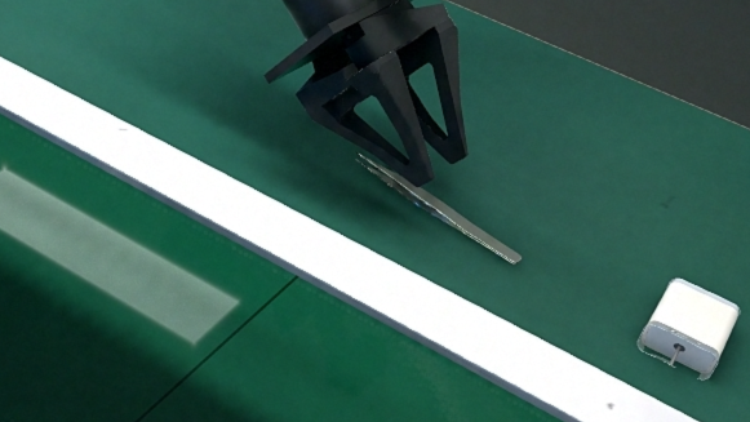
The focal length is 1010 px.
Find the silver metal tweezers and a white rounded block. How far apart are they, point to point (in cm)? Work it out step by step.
Silver metal tweezers: pixel (429, 200), depth ≈ 60.7 cm
White rounded block: pixel (689, 311), depth ≈ 54.7 cm
Offset across the image ≈ 15.1 cm
Depth offset = 60.7 - 54.7 = 6.0 cm
Straight-line distance = √(offset across the image² + depth offset²) = √(15.1² + 6.0²) = 16.2 cm
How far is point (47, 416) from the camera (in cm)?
46.9
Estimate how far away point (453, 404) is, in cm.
50.8
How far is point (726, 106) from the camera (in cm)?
220.6
